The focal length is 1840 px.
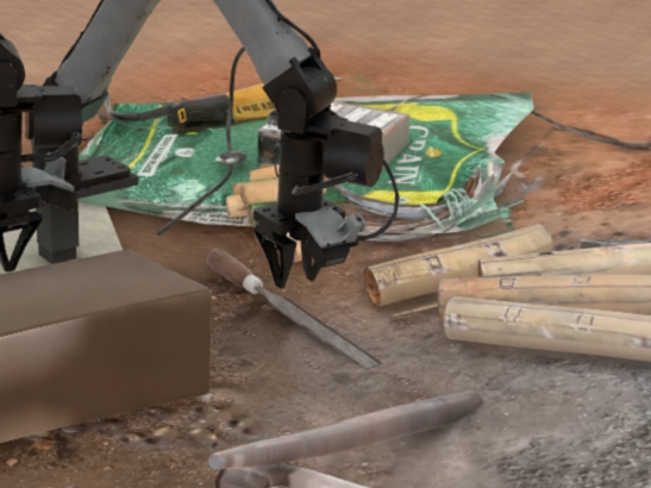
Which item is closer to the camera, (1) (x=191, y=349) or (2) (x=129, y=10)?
(1) (x=191, y=349)

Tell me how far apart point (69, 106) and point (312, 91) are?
0.296 m

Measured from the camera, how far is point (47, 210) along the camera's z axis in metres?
2.460

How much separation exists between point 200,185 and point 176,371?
2.243 feet

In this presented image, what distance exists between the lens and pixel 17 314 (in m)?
2.029

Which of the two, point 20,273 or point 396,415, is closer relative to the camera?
point 396,415

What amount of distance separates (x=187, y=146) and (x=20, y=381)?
0.948 meters

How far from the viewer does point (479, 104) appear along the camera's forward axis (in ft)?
9.747

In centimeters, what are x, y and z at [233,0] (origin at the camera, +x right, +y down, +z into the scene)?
(-11.1, -29.5, 222.7)

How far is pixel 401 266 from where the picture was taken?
237.8cm

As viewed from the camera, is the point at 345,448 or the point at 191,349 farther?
the point at 191,349

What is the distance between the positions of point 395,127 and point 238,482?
1023 millimetres

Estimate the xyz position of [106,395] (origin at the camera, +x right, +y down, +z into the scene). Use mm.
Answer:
(-247, 171, 2071)

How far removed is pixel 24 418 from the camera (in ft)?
6.614

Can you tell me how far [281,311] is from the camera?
7.774 feet

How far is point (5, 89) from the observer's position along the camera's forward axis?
218.2 cm

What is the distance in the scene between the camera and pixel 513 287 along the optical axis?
2.277 metres
